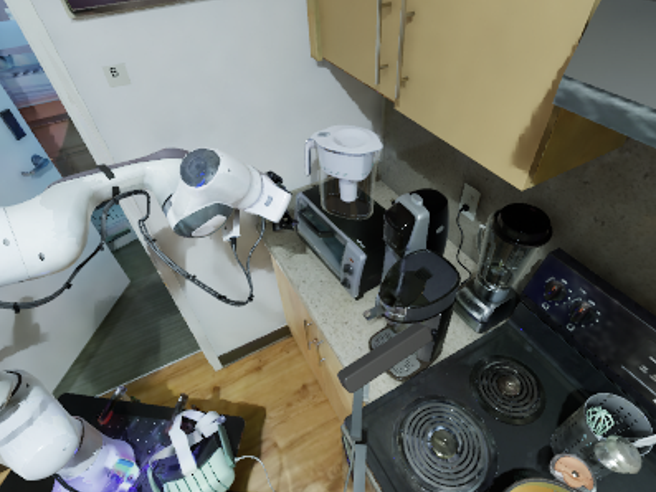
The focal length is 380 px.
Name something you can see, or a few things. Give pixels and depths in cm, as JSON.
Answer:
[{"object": "water filter pitcher", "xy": [354, 175], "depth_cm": 108.1}, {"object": "blender jar lid", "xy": [534, 222], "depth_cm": 93.0}]

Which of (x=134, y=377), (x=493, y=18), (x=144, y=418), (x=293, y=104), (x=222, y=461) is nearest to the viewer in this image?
(x=493, y=18)

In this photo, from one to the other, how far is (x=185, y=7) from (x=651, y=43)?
102.6 centimetres

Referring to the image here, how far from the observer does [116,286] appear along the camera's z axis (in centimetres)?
240.2

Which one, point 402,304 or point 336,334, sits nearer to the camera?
point 402,304

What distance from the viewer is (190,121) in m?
1.193

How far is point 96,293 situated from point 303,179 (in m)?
1.533

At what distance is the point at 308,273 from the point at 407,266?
50.6cm

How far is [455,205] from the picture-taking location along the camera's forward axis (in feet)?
4.369

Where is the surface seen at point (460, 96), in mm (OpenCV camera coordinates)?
(259, -292, 742)

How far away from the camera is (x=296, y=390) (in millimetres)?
1937

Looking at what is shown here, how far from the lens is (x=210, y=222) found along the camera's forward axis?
2.252 ft

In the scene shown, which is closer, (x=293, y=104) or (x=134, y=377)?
(x=293, y=104)

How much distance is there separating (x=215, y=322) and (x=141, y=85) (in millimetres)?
1099

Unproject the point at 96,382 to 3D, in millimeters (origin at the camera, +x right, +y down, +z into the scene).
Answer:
(-1227, 726, 2036)

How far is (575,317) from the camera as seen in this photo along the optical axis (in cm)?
85.8

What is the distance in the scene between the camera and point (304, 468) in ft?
5.509

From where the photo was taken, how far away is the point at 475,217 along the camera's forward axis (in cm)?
126.2
